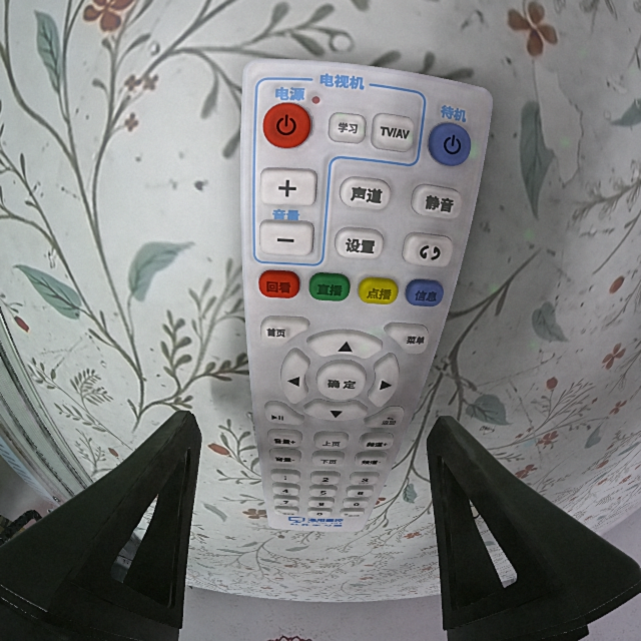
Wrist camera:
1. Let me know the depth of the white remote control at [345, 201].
0.059 meters.
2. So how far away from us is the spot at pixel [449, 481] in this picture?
0.091 meters.
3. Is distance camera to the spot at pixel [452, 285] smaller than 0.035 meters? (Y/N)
N.
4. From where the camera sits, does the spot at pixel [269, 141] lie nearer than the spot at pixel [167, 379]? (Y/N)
Y.
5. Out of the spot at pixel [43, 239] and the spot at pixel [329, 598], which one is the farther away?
The spot at pixel [329, 598].
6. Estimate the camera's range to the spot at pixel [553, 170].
0.069 meters.
